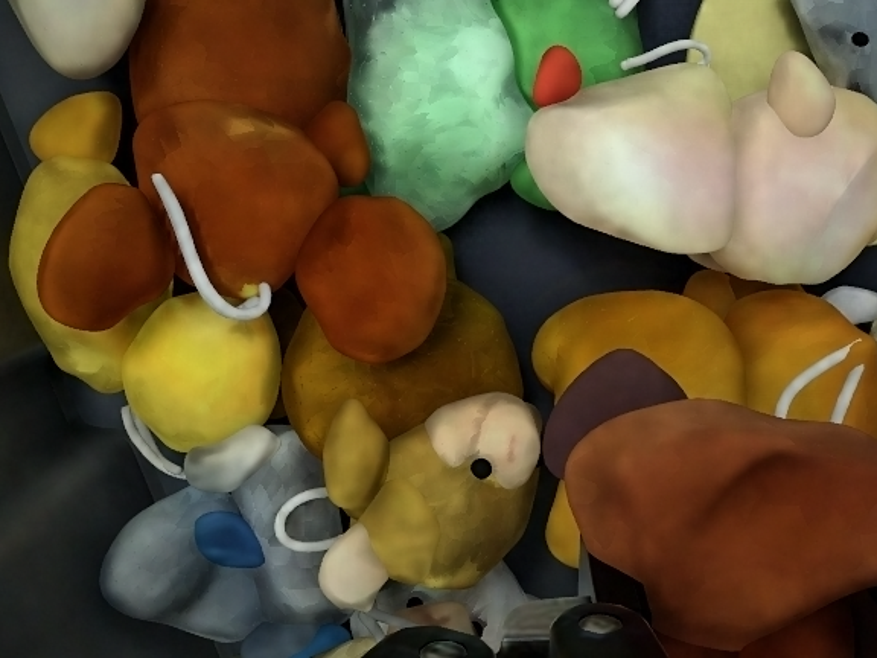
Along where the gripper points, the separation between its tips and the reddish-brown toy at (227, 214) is 29 millimetres.
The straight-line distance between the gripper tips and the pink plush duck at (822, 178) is 73 millimetres.
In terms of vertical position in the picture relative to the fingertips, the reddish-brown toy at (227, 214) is further up.
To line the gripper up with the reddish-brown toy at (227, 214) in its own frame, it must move 54 millimetres up.
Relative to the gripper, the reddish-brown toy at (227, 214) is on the left.
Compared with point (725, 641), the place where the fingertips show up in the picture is higher.
